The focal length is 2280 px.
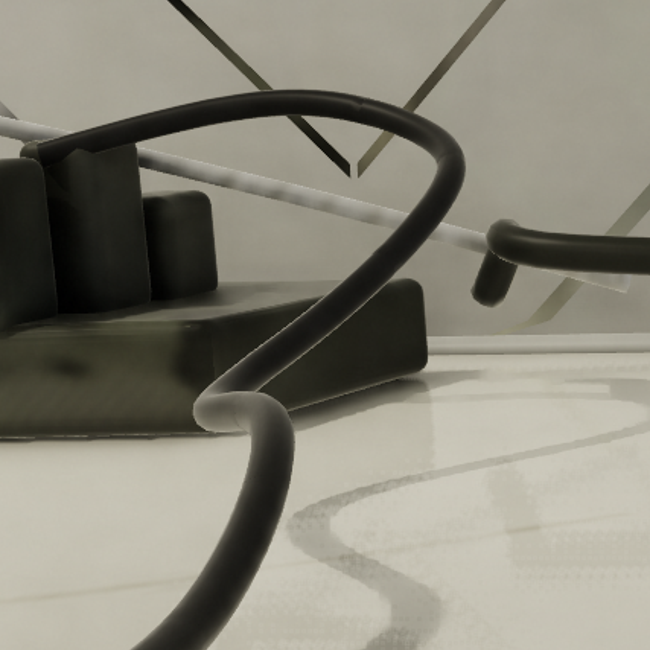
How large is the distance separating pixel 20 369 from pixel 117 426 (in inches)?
1.00

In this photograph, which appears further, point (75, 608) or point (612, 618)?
point (75, 608)

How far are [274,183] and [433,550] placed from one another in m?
0.207

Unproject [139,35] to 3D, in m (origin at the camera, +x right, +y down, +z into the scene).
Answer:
(-0.053, -0.082, 0.647)

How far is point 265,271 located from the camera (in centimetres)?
63.8

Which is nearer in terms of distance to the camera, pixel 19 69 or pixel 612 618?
pixel 612 618

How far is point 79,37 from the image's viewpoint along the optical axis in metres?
0.655

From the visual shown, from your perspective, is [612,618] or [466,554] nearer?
[612,618]

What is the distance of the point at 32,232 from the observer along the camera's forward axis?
0.507 m

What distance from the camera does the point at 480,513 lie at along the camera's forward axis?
380 mm

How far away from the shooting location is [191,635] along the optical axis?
251 millimetres

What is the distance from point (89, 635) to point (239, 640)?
0.074 ft

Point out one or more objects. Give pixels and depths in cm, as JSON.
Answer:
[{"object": "black power strip", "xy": [108, 314], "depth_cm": 51.4}]

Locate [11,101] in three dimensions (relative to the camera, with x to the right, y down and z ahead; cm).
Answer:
(-9.3, -6.6, 66.9)

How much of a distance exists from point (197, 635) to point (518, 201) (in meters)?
0.361

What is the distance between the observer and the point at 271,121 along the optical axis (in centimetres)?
63.1

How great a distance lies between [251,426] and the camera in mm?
311

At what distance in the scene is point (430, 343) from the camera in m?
0.612
